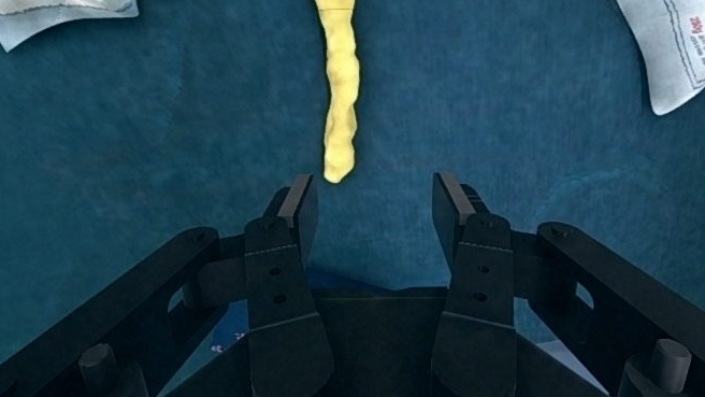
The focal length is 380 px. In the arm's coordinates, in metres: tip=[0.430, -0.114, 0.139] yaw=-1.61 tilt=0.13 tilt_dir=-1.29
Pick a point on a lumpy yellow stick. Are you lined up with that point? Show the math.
Lumpy yellow stick: pixel (337, 164)
Going straight down, the gripper lands at: (353, 135)
Gap right in the picture ~ -0.011 m
Gap up in the picture ~ -0.017 m
Picture right, in the arm's axes = (cos(yaw), sin(yaw)) = (cos(-1.61), sin(-1.61)) = (-0.039, -0.999)
Picture up, in the arm's axes = (-sin(yaw), cos(yaw)) = (0.999, -0.039)
Move = gap right * picture right + gap up * picture up = -0.011 * (-0.039, -0.999) + (-0.017) * (0.999, -0.039) = (-0.017, 0.012) m
Goal = tip + move = (0.430, -0.114) + (-0.017, 0.012) = (0.413, -0.102) m
Length of the move = sqrt((-0.017)**2 + 0.012**2) = 0.021 m
Lined up (within 0.02 m)? 0.021 >= 0.02, so no
